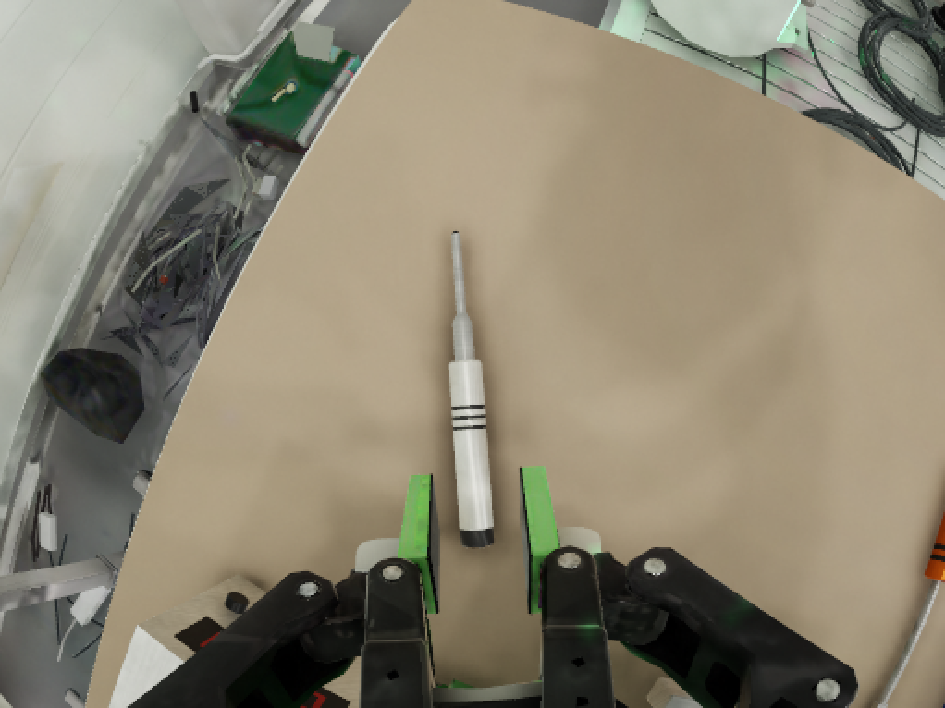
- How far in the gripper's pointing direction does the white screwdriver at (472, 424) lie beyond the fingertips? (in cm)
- About 4.7 cm, forward only.
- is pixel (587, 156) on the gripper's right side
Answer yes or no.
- yes
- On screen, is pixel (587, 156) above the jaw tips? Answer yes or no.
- Yes.
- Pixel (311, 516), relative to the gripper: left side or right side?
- Left, no doubt.
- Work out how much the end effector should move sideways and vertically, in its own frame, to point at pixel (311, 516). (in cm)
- It's 6.9 cm to the left and 4.5 cm down in the gripper's frame.
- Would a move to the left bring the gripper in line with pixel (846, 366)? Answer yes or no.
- no
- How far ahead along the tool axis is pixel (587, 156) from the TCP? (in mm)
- Estimated 119 mm.
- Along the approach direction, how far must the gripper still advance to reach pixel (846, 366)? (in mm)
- 60 mm.
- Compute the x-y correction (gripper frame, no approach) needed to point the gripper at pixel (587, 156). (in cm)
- The alignment correction needed for pixel (587, 156) in the end effector's frame is 5.5 cm to the right and 10.2 cm up.
